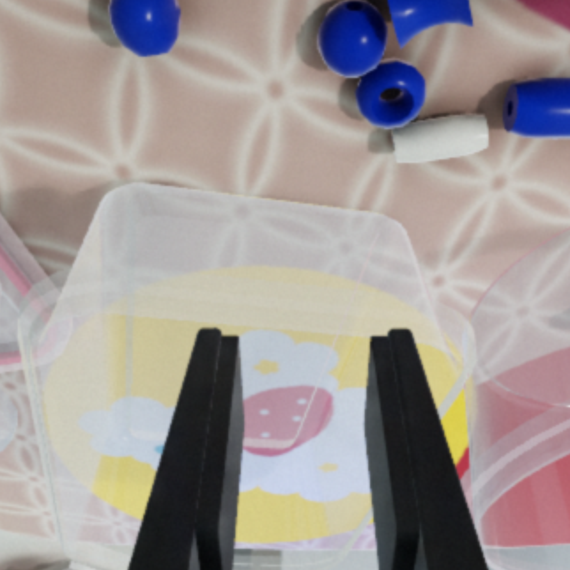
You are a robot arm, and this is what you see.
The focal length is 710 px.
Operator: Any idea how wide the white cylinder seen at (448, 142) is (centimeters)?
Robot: 1.0 cm.
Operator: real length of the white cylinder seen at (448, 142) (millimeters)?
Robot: 24 mm.
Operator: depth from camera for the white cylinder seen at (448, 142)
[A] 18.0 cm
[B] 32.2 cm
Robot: A
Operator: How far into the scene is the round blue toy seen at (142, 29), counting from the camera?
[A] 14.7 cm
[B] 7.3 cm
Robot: A
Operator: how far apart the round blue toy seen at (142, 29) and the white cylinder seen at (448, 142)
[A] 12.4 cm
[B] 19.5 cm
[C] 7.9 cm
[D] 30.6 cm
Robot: C
